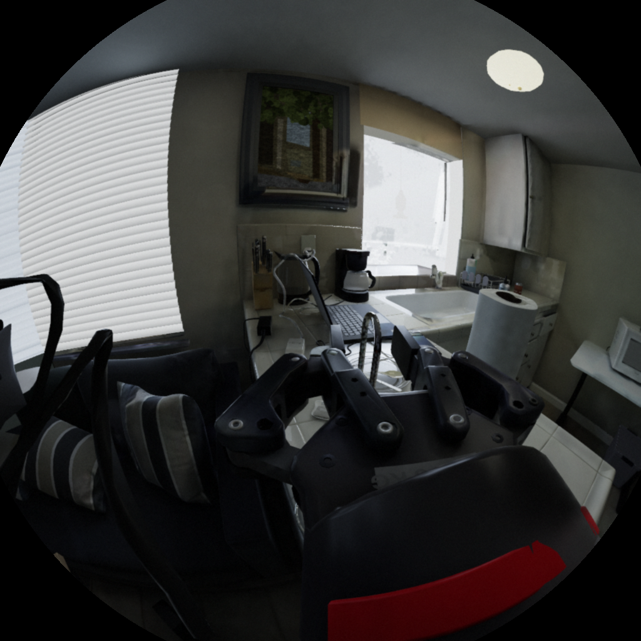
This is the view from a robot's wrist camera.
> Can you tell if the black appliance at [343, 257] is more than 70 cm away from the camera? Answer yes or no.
Yes
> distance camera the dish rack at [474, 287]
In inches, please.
62.7 in
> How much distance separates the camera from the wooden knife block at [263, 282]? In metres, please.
1.015 m
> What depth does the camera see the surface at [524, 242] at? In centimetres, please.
128.1 cm
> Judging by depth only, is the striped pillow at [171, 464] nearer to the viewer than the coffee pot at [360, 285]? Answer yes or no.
Yes
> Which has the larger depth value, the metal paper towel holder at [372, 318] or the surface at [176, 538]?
The surface at [176, 538]
